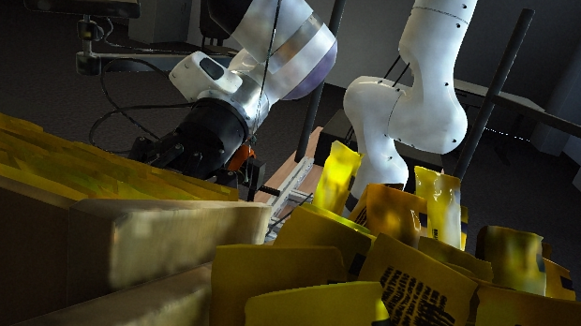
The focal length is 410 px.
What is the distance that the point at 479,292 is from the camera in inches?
3.45

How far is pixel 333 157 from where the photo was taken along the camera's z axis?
0.139m

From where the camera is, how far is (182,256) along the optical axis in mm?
95

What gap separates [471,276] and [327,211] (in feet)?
0.161

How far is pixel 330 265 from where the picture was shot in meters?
0.083

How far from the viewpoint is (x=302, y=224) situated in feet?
0.395

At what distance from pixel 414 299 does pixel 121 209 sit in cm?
7.5

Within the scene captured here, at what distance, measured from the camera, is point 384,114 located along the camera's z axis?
2.619ft

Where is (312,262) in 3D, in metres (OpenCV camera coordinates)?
(0.004, 0.020, 0.082)

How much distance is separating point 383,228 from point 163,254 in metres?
0.092

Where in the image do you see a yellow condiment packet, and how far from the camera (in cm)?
(344, 163), 14.9 cm

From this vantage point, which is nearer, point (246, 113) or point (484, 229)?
point (484, 229)

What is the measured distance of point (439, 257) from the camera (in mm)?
132

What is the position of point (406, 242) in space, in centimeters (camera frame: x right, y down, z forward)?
(4.3, 3.0, 15.3)

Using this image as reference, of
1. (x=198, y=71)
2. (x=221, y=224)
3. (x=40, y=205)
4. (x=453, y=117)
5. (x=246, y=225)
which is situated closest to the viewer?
(x=40, y=205)

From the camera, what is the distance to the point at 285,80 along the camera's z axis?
517mm

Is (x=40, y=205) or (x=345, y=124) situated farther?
(x=345, y=124)

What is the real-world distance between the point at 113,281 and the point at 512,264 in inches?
5.10
